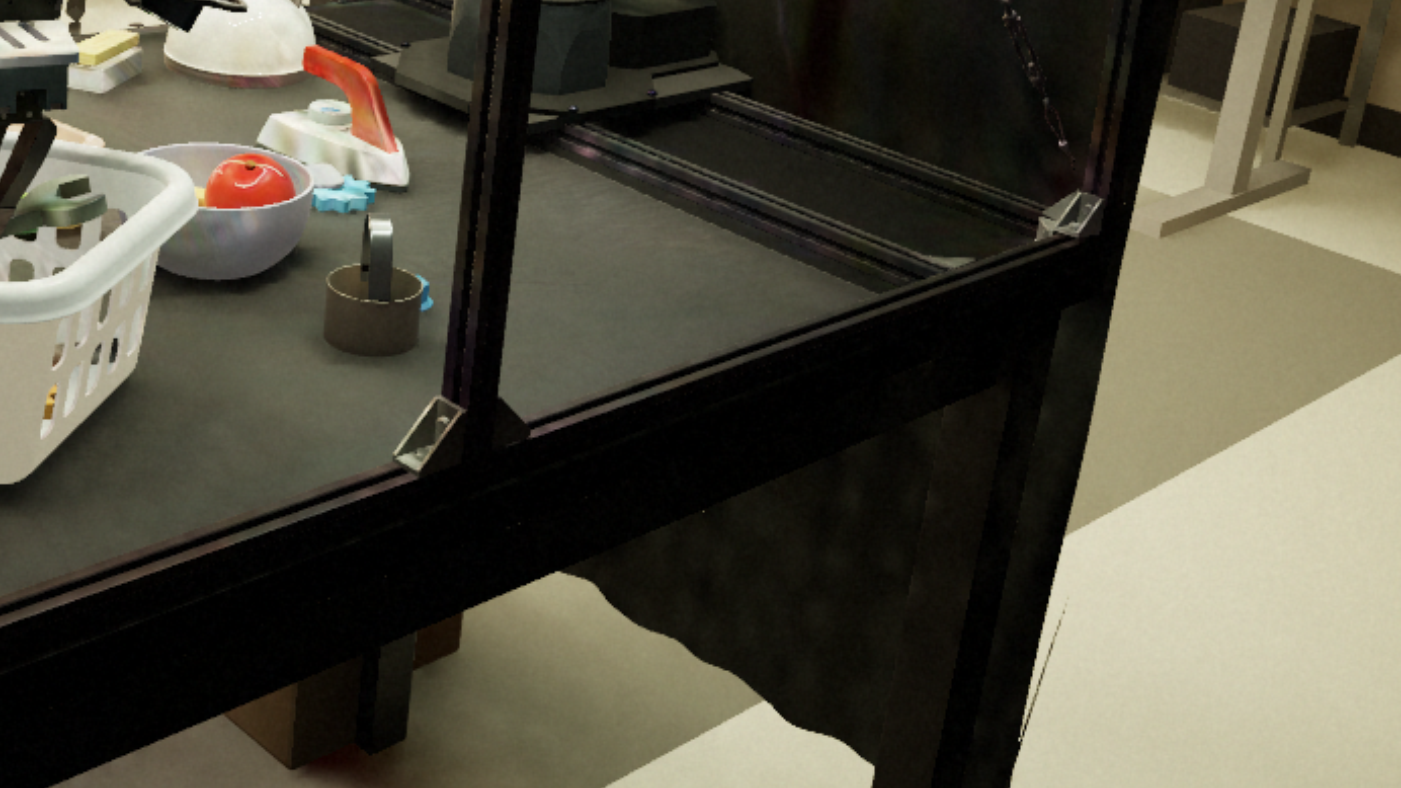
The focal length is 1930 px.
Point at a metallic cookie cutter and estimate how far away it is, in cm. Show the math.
Location: (389, 314)
Edges: (369, 356), (380, 212)
Apparent span = sqrt((380 - 369)^2 + (356 - 212)^2) = 144 px
Physical span ≈ 8.0 cm
Depth = focal length * physical span / apparent span = 1930 * 8.0 / 144 = 107.2 cm
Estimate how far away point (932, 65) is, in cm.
142.6
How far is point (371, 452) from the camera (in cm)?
97.1
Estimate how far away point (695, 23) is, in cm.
160.9
